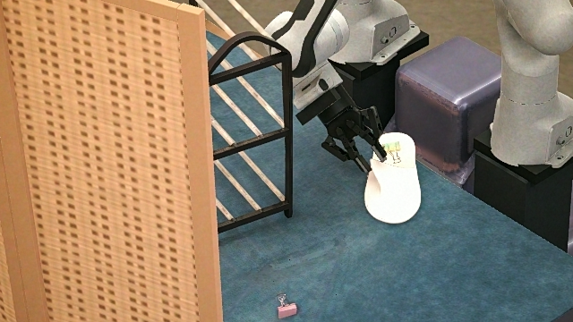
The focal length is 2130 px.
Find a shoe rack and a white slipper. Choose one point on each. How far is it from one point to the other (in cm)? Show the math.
Shoe rack: at (240, 38), depth ≈ 384.6 cm
White slipper: at (388, 183), depth ≈ 415.7 cm
Gap across the image ≈ 38.7 cm
Depth gap = 415.7 − 384.6 = 31.1 cm
Straight-line distance = √(gap across the image² + depth gap²) = √(38.7² + 31.1²) = 49.6 cm
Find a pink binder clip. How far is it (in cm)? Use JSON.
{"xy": [290, 310], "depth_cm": 389.1}
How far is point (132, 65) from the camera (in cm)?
311.9
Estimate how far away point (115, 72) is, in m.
3.14
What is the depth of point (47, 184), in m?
3.35
